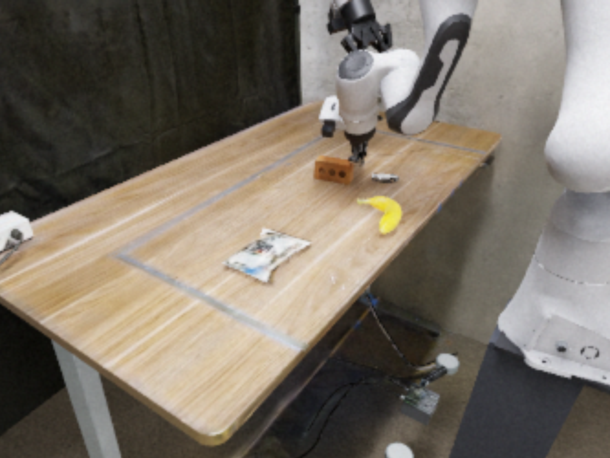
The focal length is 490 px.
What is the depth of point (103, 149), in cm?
127.3
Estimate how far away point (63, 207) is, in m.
1.22
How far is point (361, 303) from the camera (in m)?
2.24
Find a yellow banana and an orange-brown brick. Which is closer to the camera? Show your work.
Yellow banana: at (391, 220), depth ~ 106.1 cm
Orange-brown brick: at (345, 169), depth ~ 126.8 cm
Compare the depths: 106.1 < 126.8
Closer: yellow banana
